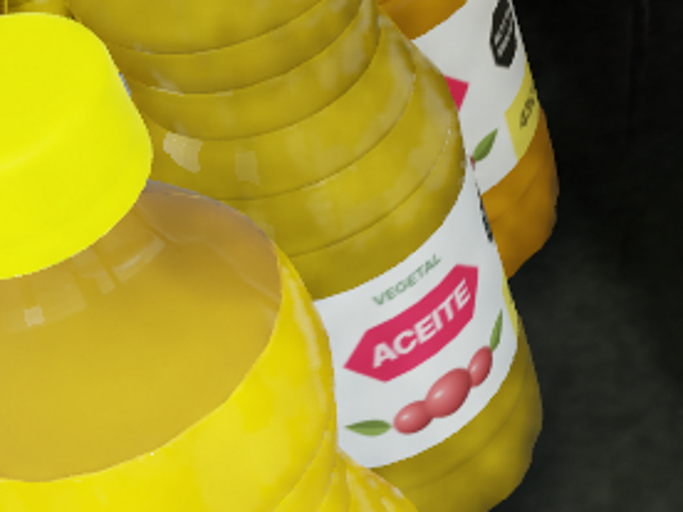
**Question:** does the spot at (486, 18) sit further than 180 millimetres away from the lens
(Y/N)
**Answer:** Y.

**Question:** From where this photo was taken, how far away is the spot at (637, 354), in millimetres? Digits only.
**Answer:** 475

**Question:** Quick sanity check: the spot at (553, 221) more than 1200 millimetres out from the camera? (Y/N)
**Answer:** N.

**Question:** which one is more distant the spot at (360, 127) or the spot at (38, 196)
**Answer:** spot at (360, 127)

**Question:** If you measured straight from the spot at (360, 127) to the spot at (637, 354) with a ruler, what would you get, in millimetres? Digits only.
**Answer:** 116

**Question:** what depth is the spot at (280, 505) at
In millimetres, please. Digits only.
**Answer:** 292

